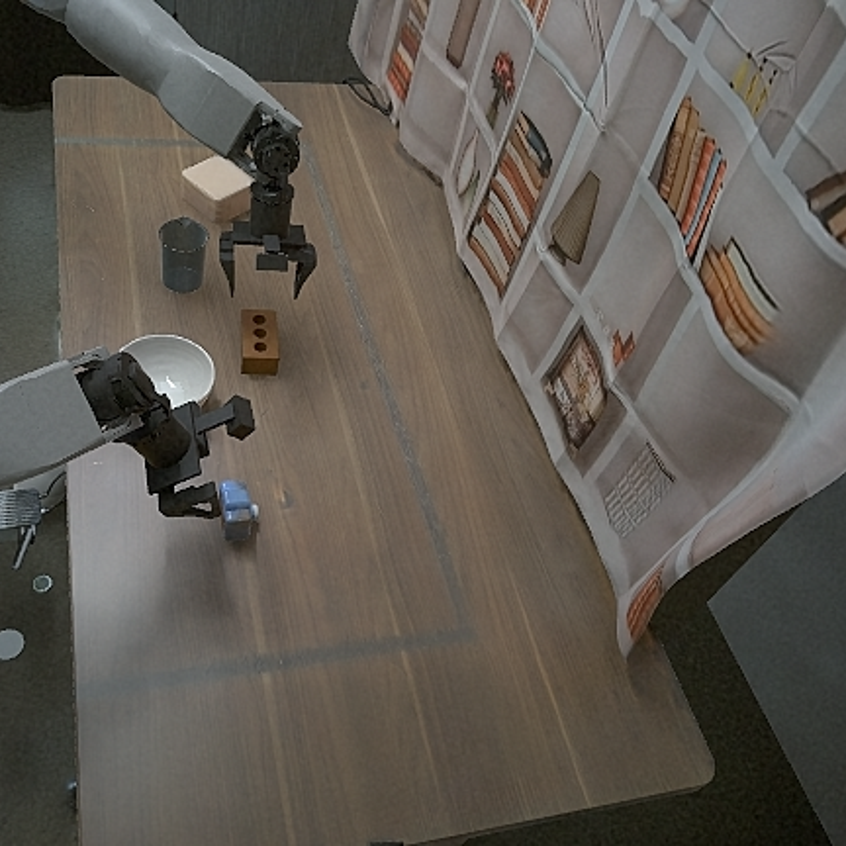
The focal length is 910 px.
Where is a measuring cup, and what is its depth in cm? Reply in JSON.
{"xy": [179, 279], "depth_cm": 142.2}
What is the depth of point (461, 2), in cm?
154.0
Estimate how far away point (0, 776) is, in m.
1.77
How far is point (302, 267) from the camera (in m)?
1.28
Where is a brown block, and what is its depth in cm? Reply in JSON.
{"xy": [265, 341], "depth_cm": 136.4}
